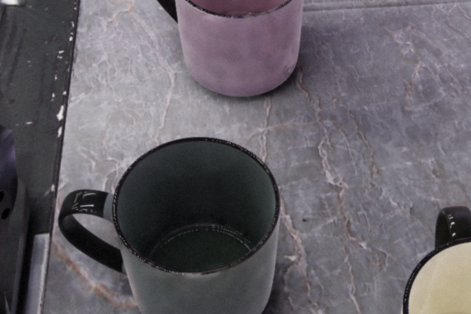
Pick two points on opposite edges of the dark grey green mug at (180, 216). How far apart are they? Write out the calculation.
Physical size ≈ 11.2 cm
Opposite edges: (130, 165), (266, 304)
Size in pixels = √((266 - 130)² + (304 - 165)²) = 194 px
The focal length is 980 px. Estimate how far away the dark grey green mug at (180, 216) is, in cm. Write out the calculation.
Depth = focal length · physical size / size in pixels = 980 · 11.2 / 194 = 56.6 cm
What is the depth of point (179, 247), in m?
0.603
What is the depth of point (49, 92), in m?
0.699
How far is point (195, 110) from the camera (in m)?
0.691
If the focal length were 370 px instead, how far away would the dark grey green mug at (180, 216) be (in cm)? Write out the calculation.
Depth = focal length · physical size / size in pixels = 370 · 11.2 / 194 = 21.4 cm
